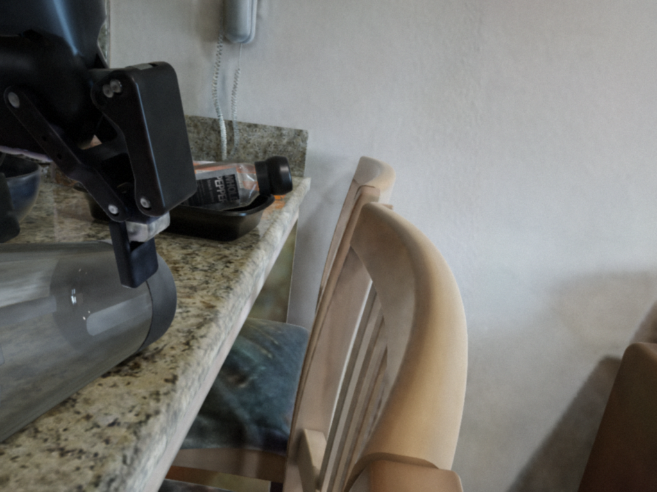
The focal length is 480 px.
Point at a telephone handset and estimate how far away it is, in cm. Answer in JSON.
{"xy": [241, 15], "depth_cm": 97.8}
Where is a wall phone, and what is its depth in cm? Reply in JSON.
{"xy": [219, 113], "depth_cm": 105.7}
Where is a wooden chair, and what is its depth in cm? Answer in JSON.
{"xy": [424, 352], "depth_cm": 20.6}
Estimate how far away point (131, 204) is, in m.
0.212
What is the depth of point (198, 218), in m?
0.540
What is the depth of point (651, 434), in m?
1.032
